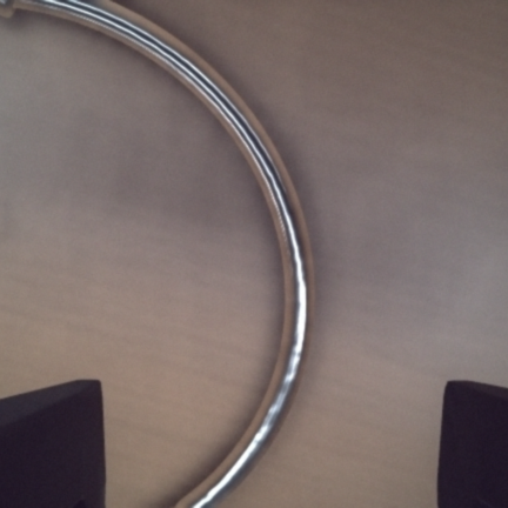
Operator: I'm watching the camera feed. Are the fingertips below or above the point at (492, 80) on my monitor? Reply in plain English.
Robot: In the camera image, the fingertips are below the point at (492, 80).
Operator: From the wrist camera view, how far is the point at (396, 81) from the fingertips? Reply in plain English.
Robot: approx 0.054 m
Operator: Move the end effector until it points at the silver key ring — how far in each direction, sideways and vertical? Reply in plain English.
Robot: It needs 0.019 m to the left and 0.039 m up.
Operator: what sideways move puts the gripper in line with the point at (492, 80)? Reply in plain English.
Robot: Maybe 0.030 m to the right.
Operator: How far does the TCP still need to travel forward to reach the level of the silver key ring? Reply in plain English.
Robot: That'd be 0.037 m.
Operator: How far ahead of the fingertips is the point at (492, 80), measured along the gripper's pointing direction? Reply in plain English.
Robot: Looks like 0.040 m.
